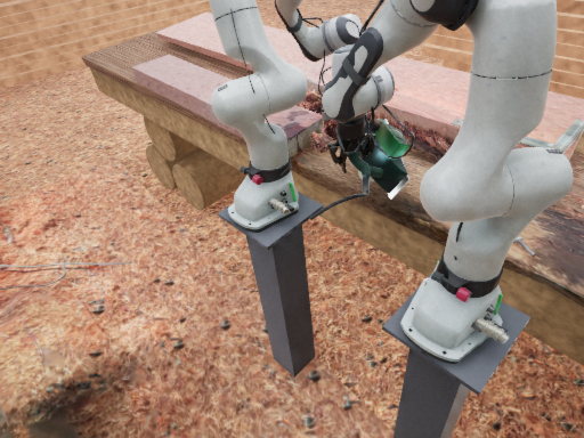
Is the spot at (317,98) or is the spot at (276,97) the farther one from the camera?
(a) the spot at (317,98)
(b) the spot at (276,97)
a
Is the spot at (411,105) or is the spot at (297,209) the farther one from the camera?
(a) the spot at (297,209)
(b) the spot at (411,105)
b
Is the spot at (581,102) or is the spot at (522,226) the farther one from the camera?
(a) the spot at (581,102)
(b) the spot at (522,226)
a
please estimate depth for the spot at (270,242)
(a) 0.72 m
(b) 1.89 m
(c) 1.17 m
c
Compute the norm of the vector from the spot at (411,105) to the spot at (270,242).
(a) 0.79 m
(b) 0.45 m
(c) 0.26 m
a
